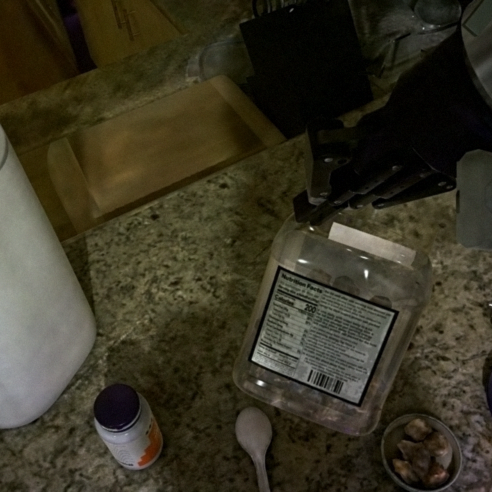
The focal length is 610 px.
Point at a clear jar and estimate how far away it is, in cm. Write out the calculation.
Pixel: (297, 353)
Edges: (263, 275), (413, 334)
Apparent size = √((413 − 263)² + (334 − 275)²) = 161 px
True size ≈ 11.9 cm
Distance from the camera = focal length × true size / apparent size = 610 × 11.9 / 161 = 45.1 cm
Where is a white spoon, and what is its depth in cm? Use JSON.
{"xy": [253, 435], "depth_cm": 59.9}
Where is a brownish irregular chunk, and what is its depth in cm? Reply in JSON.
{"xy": [437, 473], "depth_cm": 56.4}
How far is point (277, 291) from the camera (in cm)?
45.9
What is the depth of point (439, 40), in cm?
108.6
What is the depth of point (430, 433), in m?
0.603
